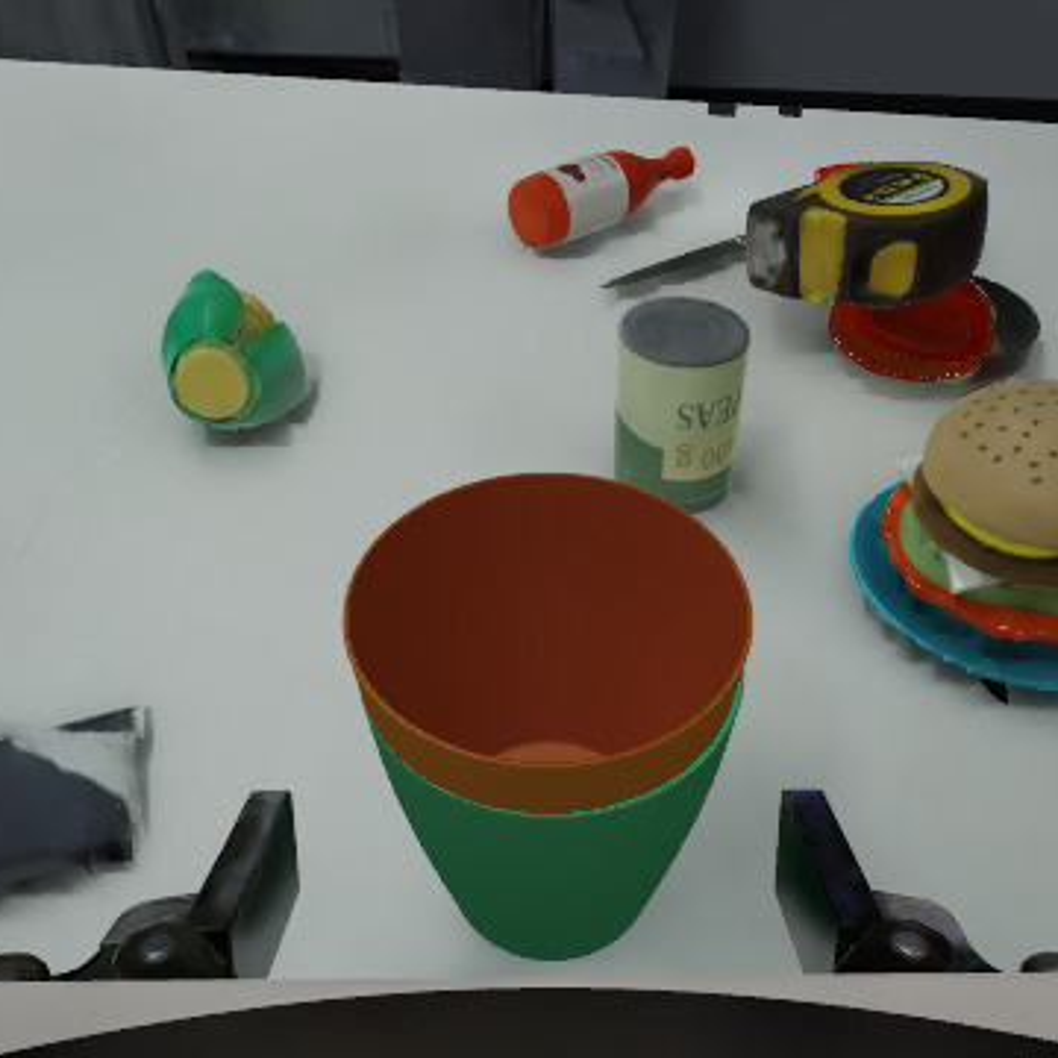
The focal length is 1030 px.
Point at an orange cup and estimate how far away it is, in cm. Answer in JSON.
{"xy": [595, 674], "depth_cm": 25.5}
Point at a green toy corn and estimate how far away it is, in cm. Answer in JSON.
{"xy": [260, 354], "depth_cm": 38.4}
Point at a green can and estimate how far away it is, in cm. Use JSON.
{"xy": [686, 395], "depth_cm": 32.9}
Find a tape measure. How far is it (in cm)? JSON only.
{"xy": [921, 230], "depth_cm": 38.8}
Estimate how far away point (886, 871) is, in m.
0.260
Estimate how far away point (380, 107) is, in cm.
65.8
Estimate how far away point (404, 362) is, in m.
0.435
